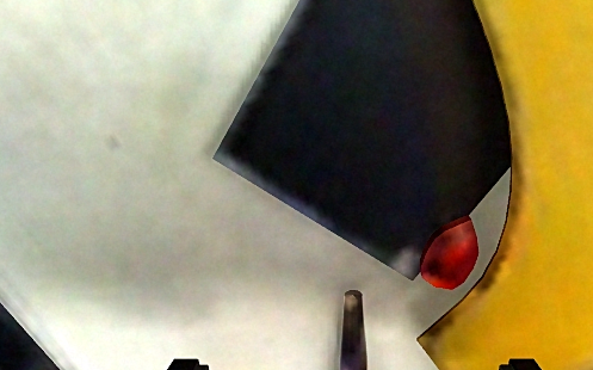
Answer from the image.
Point 411,209 is at a depth of thirteen centimetres.
Point 266,136 has a depth from the camera of thirteen centimetres.
The distance from the camera to point 365,97 comes out to twelve centimetres.
From the lens, point 442,195 is about thirteen centimetres away.
Point 418,61 is at a depth of eleven centimetres.
The z-distance from the camera to point 394,180 is thirteen centimetres.
Measured from the camera, point 403,69 is twelve centimetres away.
The distance from point 442,195 to point 411,209 is one centimetre.
